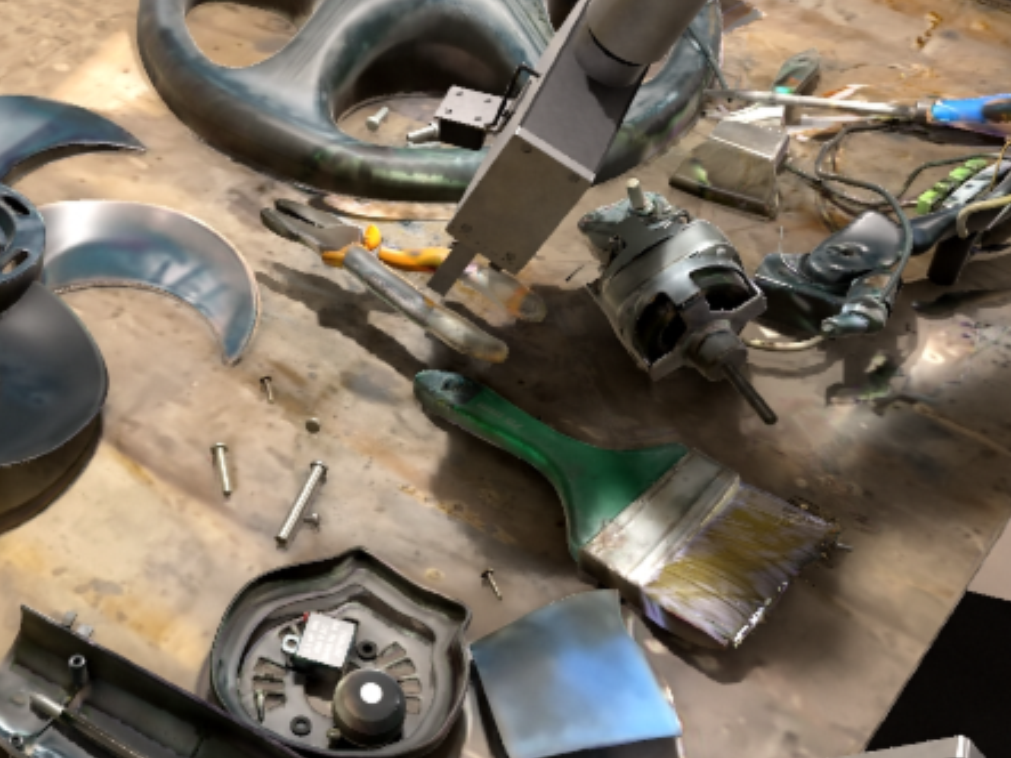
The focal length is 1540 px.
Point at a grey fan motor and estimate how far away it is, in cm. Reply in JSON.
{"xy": [678, 270], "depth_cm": 82.2}
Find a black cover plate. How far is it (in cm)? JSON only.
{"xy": [247, 608], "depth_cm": 74.1}
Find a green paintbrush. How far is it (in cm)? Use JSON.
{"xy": [644, 519], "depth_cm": 78.2}
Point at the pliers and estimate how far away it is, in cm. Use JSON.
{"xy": [416, 307], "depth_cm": 85.2}
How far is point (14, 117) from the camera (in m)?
1.003
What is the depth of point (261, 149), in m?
0.993
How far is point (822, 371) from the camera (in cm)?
88.5
